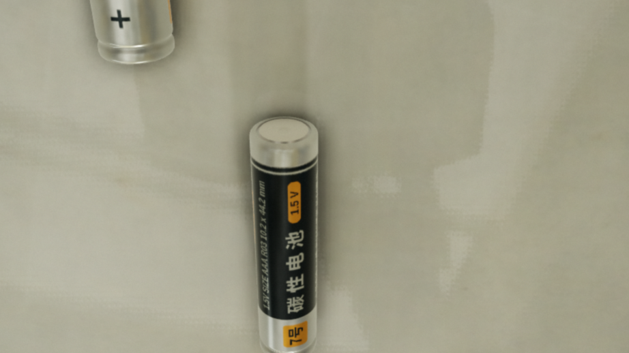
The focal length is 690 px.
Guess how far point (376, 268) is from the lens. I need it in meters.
I'd estimate 0.123 meters.

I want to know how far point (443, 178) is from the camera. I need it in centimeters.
Roughly 11.4 centimeters.

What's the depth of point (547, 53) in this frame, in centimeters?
It's roughly 10.2 centimeters from the lens.

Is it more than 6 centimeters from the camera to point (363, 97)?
yes

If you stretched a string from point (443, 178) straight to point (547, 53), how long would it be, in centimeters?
Just about 2.6 centimeters.

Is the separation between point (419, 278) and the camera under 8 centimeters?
no

